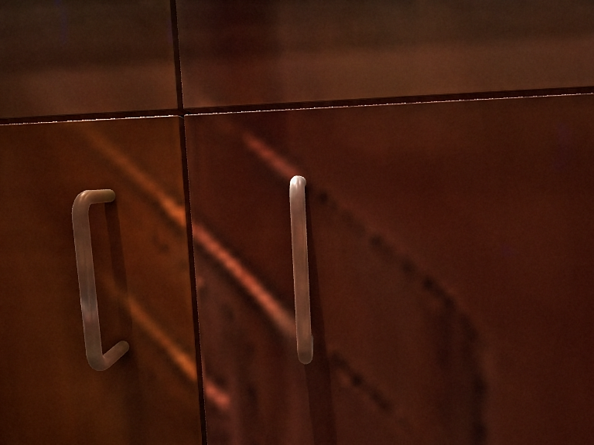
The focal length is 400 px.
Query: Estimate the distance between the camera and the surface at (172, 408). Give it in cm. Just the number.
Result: 25.5
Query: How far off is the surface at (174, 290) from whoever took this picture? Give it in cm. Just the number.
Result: 24.7
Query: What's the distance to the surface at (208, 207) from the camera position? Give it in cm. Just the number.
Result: 24.0
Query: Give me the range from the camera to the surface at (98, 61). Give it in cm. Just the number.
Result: 23.5
